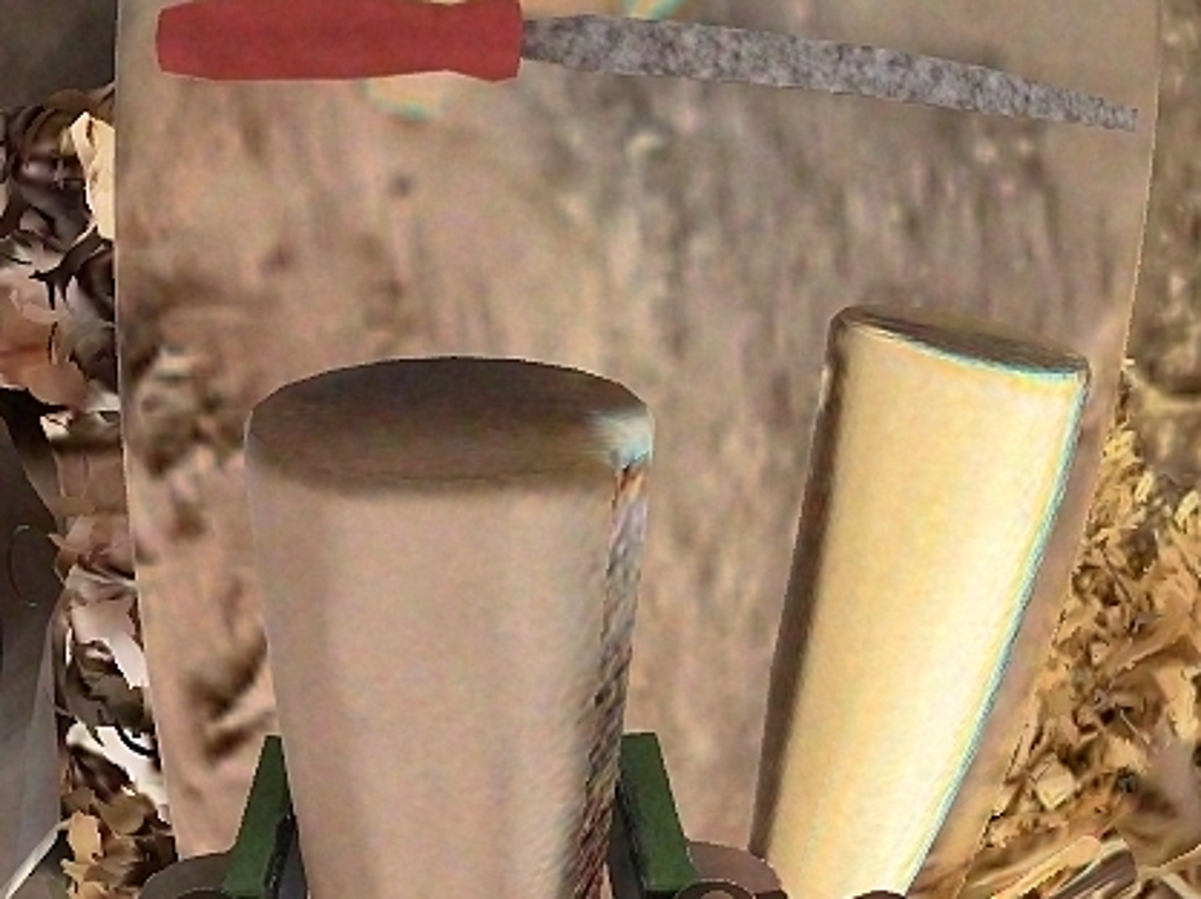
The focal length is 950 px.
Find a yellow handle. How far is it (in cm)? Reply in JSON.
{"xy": [929, 489], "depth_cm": 14.3}
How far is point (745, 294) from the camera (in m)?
0.178
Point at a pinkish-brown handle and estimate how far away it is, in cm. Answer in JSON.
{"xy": [489, 673], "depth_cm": 10.2}
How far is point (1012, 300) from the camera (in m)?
0.181
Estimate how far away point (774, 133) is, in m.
0.170
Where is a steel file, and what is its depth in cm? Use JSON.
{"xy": [409, 47], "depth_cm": 14.8}
